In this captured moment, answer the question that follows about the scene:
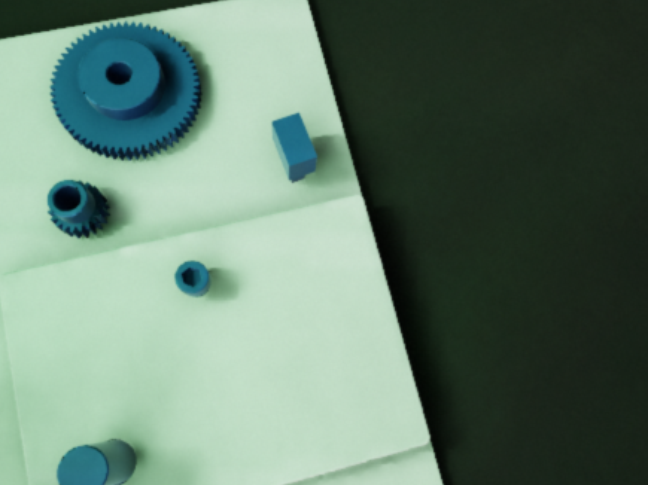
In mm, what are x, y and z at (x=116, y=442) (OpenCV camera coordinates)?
(-76, 73, 232)

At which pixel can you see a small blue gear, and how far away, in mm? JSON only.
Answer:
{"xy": [88, 200], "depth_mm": 256}

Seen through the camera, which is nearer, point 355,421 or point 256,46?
point 355,421

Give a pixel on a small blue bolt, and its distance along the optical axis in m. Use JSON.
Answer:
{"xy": [191, 274], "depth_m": 0.246}

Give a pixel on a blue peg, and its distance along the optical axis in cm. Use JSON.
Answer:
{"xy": [103, 464], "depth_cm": 20.4}

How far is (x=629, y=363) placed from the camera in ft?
0.911

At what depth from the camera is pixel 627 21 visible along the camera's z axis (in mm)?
322

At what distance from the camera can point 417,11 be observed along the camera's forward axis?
0.316 meters

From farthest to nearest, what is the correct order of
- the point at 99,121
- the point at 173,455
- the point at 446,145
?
the point at 446,145 → the point at 99,121 → the point at 173,455

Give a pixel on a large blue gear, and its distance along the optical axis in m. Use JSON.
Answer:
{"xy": [116, 116], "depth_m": 0.272}

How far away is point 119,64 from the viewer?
0.895 feet

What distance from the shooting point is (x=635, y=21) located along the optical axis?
0.322 metres

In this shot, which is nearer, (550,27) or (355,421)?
(355,421)

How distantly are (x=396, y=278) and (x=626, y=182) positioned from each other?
0.399 ft

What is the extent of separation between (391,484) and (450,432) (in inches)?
1.34

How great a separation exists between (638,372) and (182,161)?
0.730ft

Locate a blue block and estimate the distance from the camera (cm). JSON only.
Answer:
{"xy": [292, 155], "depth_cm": 25.8}

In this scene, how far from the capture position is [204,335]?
0.251m

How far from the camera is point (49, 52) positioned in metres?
0.293

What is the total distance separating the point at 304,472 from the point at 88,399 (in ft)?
0.284

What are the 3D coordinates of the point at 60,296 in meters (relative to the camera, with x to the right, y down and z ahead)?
(-0.103, 0.021, 0.252)

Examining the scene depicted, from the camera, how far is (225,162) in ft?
0.932
